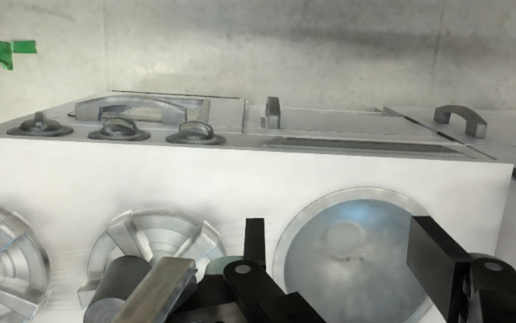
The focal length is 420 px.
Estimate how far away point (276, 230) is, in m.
0.388
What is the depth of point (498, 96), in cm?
80.3
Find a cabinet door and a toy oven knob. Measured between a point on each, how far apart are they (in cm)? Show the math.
Cabinet door: at (365, 125), depth ≈ 55.0 cm
Toy oven knob: at (115, 124), depth ≈ 40.8 cm
Difference in the image plane ≈ 27.6 cm
Depth difference = 55.0 - 40.8 = 14.2 cm
Straight-line distance = sqrt(difference in the image plane^2 + depth difference^2) = sqrt(27.6^2 + 14.2^2) = 31.0 cm
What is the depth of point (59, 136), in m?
0.401
